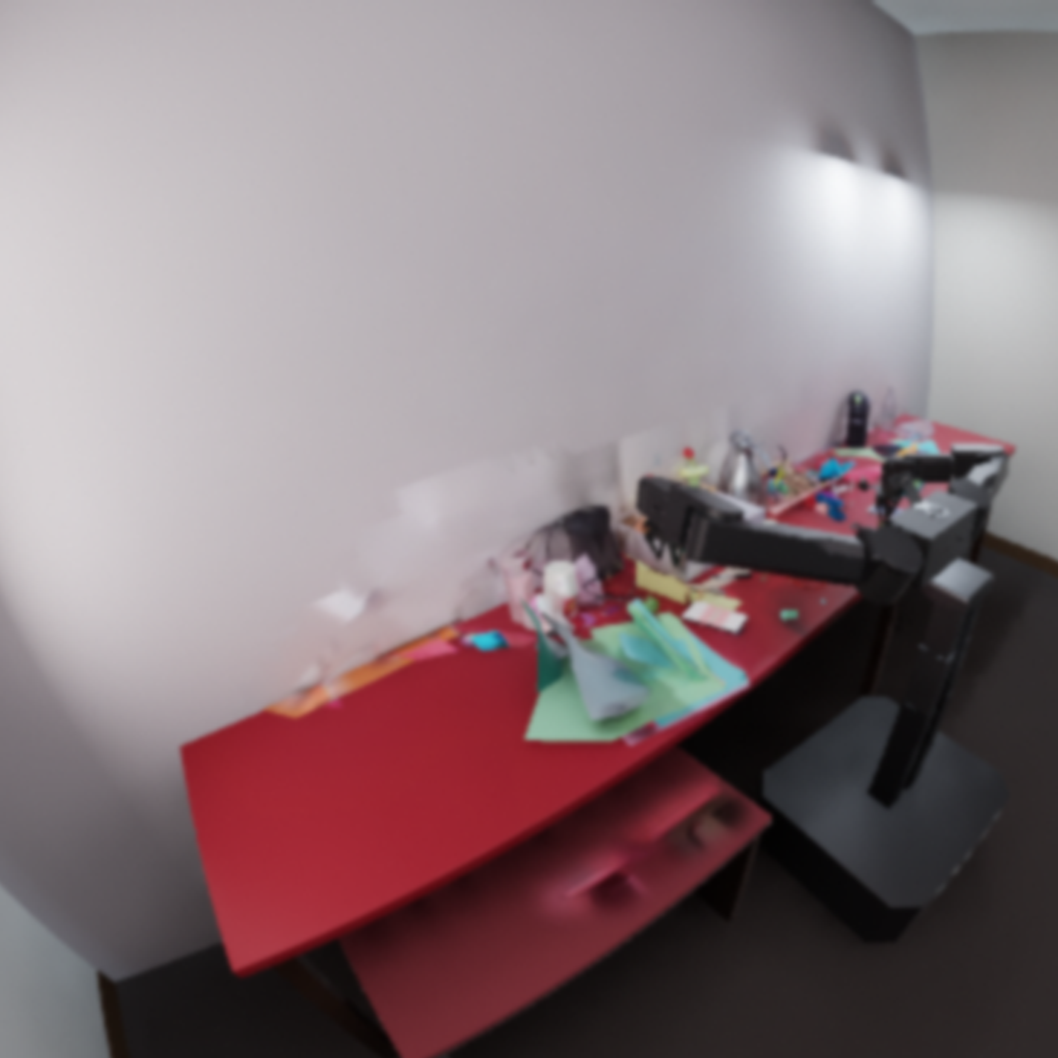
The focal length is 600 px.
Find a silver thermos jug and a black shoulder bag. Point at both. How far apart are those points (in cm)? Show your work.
Silver thermos jug: pixel (732, 481), depth ≈ 173.9 cm
Black shoulder bag: pixel (605, 553), depth ≈ 156.5 cm
Gap across the image ≈ 47.7 cm
Depth gap = 173.9 - 156.5 = 17.4 cm
Total distance = √(gap across the image² + depth gap²) = √(47.7² + 17.4²) = 50.8 cm
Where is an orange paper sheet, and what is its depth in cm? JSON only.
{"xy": [354, 674], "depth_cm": 133.1}
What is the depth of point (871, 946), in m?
1.16
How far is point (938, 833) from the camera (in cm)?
117.7
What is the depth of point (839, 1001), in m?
1.05
